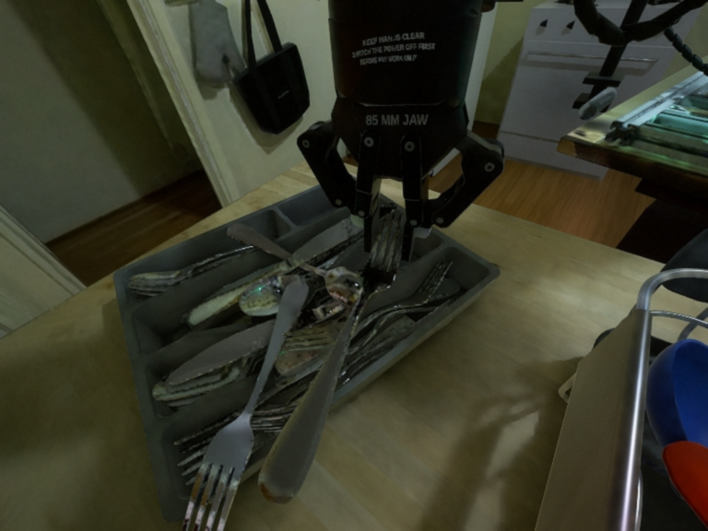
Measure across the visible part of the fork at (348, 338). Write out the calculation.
True size ≈ 18.9 cm
Endpoints: (269, 502), (396, 240)
Size in the image = √((396 - 269)² + (502 - 240)²) = 291 px
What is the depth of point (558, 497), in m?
0.138
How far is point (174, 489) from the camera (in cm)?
17.9
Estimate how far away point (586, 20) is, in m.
0.177
